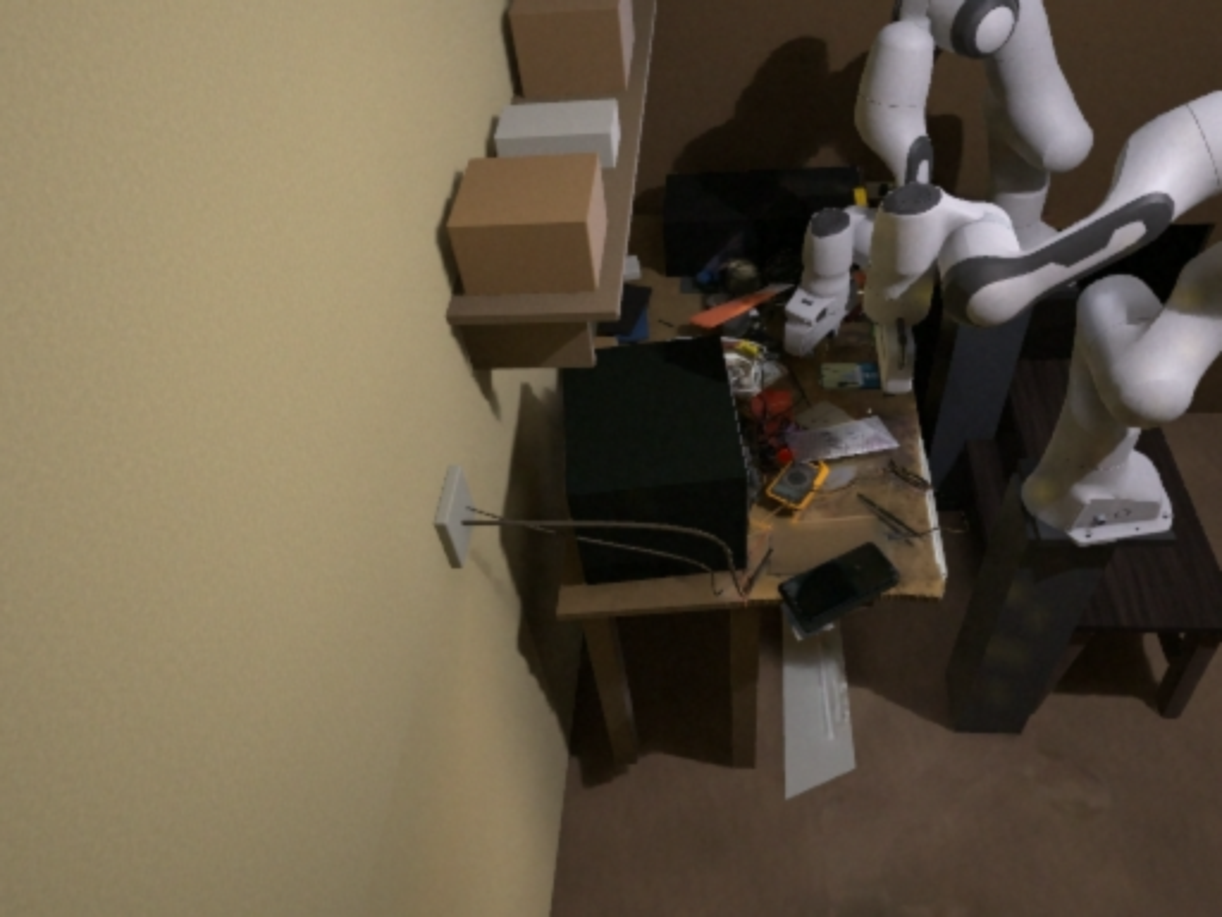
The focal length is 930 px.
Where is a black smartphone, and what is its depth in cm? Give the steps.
Pixel: (819, 600)
Opposite edges: (792, 605), (887, 557)
Size in the image = √((887 − 792)² + (605 − 557)²) = 106 px
Real size ≈ 17.9 cm
Distance from the camera = focal length × real size ÷ size in the image = 930 × 17.9 ÷ 106 = 157.0 cm
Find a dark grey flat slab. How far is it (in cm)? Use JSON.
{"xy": [800, 624], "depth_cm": 144.4}
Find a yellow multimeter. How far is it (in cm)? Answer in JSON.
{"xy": [795, 481], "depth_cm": 159.4}
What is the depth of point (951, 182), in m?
2.113
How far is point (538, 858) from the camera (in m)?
1.780
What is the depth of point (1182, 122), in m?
1.035
